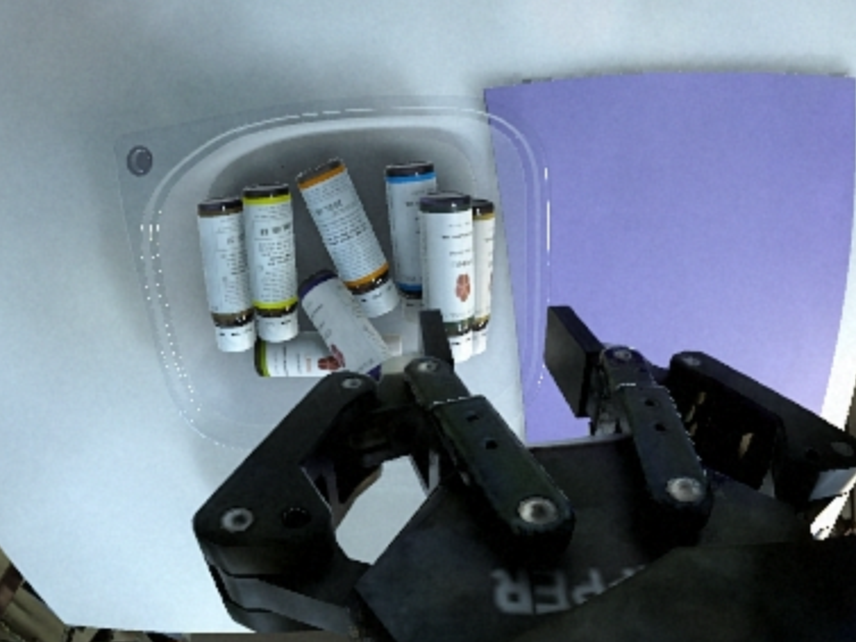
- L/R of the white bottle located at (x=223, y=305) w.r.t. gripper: Left.
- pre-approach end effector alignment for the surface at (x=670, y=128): Right: 11.7 cm / up: 7.2 cm.
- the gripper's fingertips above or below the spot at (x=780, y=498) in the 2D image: Above.
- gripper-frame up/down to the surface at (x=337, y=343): Down: 3.4 cm.
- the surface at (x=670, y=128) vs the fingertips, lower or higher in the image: Higher.
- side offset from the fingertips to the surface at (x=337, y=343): Left: 5.9 cm.
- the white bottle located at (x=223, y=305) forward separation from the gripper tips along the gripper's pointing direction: 7.9 cm.
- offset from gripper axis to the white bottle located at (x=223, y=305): Left: 11.7 cm / down: 1.8 cm.
